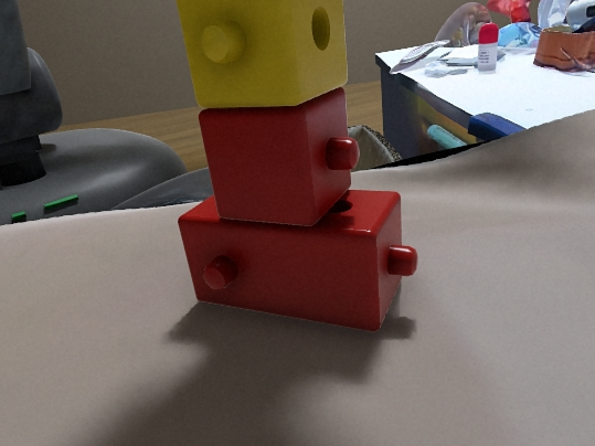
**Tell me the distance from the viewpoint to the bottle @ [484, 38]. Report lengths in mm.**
The depth is 873 mm.

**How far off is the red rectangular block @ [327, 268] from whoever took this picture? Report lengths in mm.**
137 mm, roughly.

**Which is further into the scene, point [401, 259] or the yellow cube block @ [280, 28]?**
Point [401, 259], by depth.

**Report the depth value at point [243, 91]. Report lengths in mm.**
Roughly 124 mm.

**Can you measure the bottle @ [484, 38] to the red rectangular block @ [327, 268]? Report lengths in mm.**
Approximately 890 mm.

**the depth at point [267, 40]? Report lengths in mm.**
Depth: 115 mm.

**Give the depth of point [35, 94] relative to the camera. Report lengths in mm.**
It's roughly 713 mm from the lens.

